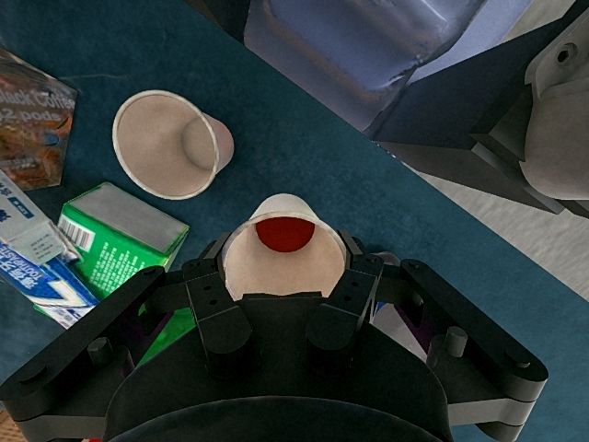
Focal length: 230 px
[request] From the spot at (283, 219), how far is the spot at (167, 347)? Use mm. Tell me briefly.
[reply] They're about 138 mm apart.
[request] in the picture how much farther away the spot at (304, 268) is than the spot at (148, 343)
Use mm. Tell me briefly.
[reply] Something like 88 mm.
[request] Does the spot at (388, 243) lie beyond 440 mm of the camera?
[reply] No.
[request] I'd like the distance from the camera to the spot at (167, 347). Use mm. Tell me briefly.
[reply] About 67 mm from the camera.
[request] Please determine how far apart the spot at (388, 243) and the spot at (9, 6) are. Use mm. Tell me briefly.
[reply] Around 424 mm, point to point.
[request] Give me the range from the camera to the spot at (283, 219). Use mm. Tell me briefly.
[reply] It's about 196 mm away.
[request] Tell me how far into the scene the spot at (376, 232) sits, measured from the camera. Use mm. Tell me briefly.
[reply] Roughly 271 mm.
